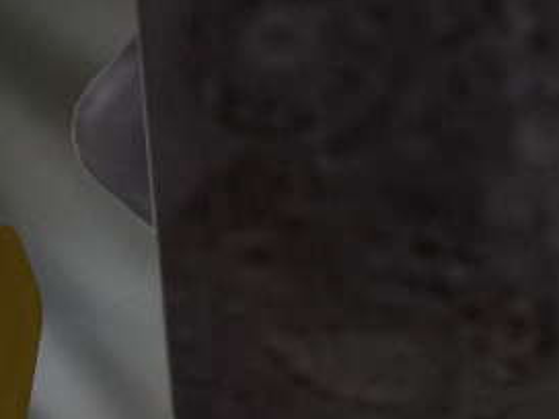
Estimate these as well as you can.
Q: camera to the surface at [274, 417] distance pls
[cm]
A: 14.1 cm
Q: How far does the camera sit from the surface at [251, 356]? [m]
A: 0.138 m
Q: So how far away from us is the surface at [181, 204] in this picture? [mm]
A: 128 mm
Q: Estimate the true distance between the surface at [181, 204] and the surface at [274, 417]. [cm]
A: 3.9 cm
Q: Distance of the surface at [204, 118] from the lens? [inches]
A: 4.9 in
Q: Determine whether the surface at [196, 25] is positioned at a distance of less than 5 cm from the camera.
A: Nope
